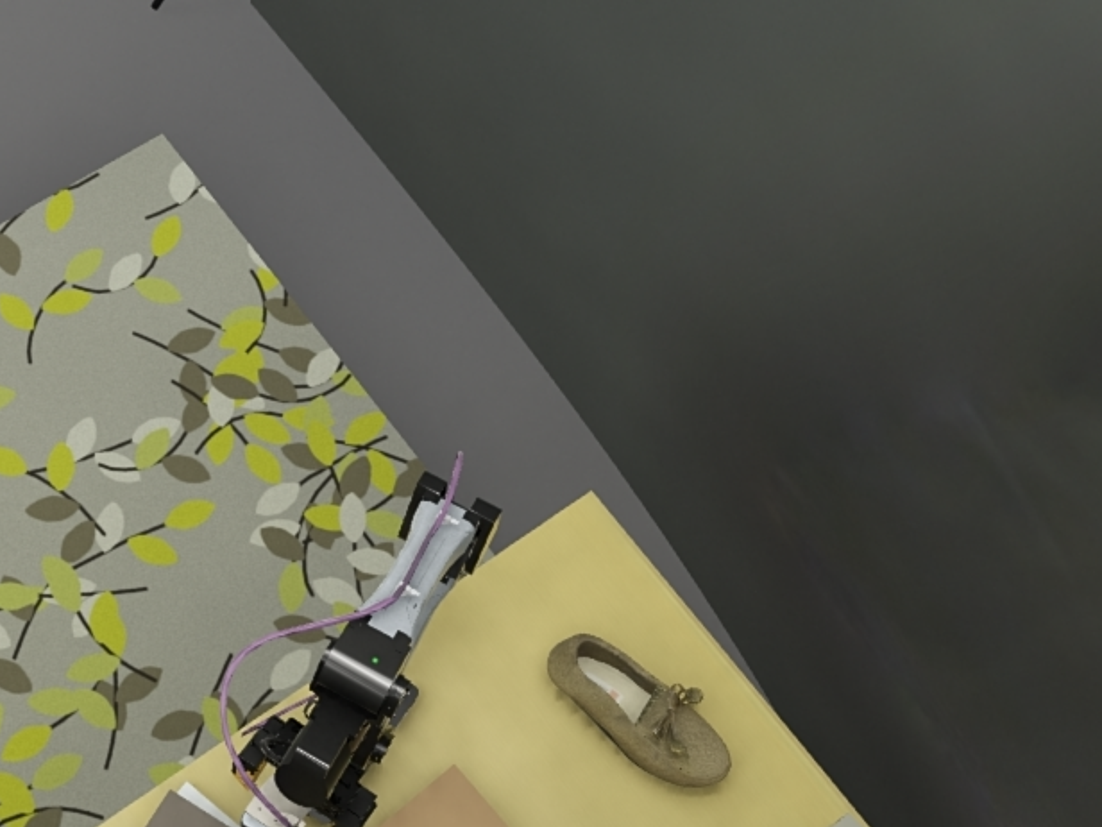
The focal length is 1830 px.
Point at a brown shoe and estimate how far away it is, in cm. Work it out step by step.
Pixel: (648, 700)
Endpoints: (547, 666), (729, 758)
Size in the image = sqrt((729 - 547)^2 + (758 - 666)^2) = 204 px
True size ≈ 23.6 cm
Depth = focal length * true size / size in the image = 1830 * 23.6 / 204 = 211.7 cm
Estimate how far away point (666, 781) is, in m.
2.15
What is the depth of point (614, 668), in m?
2.19
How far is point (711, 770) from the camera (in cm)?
213.1
